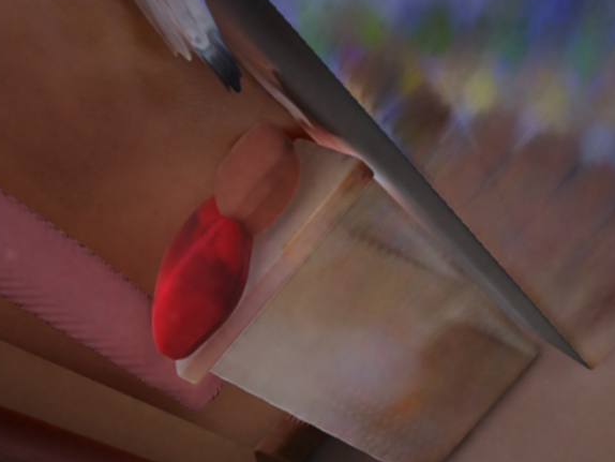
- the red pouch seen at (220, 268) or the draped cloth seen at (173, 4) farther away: The red pouch
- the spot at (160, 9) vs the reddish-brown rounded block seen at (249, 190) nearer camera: The spot at (160, 9)
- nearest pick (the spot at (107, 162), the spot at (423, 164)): The spot at (423, 164)
